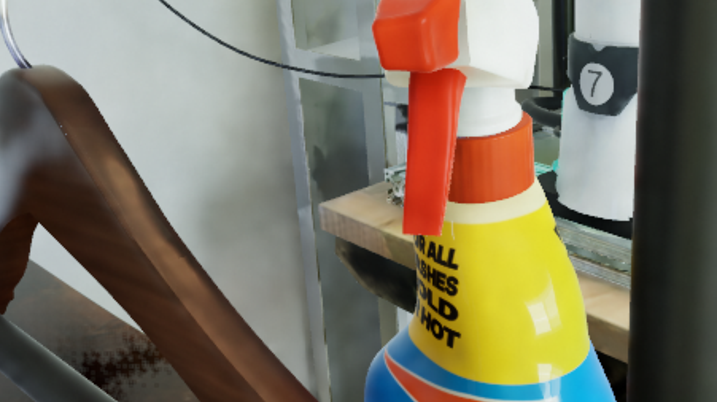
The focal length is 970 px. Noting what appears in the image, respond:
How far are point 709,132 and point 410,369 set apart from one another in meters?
0.213

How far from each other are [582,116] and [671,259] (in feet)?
2.362

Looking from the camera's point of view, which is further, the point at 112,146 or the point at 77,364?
the point at 77,364

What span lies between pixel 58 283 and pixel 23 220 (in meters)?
0.448

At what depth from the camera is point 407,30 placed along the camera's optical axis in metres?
0.222

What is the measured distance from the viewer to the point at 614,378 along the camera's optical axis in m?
0.763

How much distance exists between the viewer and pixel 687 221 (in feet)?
0.354

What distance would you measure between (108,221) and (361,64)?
0.989m

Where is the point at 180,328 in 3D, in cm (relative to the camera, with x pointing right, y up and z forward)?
(-4.5, -3.2, 24.6)

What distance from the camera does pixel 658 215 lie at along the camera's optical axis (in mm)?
110

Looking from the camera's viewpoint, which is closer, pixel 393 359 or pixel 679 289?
pixel 679 289

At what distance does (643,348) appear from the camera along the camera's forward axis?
11.7 centimetres

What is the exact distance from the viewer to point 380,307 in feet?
4.402

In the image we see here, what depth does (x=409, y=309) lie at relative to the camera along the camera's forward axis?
3.157ft

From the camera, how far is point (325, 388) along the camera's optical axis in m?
1.543

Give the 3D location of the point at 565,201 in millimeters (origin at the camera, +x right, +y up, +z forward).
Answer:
(177, 0, 839)

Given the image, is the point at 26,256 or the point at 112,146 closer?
the point at 112,146
